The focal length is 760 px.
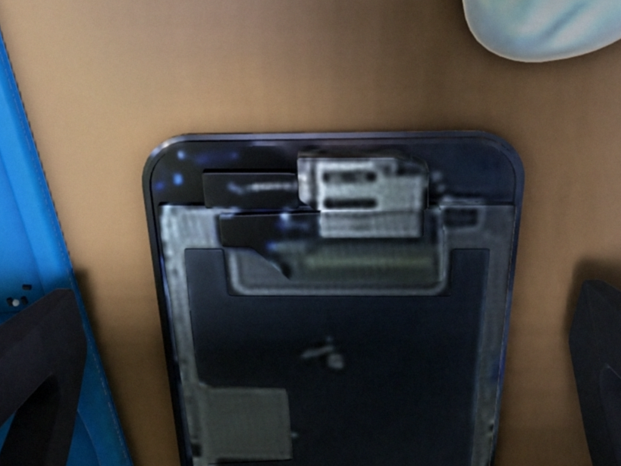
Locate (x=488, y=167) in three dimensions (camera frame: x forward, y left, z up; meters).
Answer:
(0.126, -0.030, 0.011)

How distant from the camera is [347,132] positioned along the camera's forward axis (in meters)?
0.127

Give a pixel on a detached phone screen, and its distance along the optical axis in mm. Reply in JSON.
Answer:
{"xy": [376, 239], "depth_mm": 130}

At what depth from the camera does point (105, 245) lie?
0.454 ft

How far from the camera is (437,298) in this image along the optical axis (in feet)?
0.443

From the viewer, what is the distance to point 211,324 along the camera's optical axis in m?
0.140

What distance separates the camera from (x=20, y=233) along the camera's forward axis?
5.38 inches

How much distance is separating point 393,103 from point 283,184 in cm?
2.3

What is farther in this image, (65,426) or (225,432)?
(225,432)

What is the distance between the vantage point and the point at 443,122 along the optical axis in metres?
0.126

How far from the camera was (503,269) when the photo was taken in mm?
133

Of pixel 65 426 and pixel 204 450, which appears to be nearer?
pixel 65 426

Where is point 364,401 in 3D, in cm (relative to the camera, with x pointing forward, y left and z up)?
(14.6, -1.0, -3.3)

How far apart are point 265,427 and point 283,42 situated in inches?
2.95

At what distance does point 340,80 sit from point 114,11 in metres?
0.037

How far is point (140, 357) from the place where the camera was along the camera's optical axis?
0.489 ft
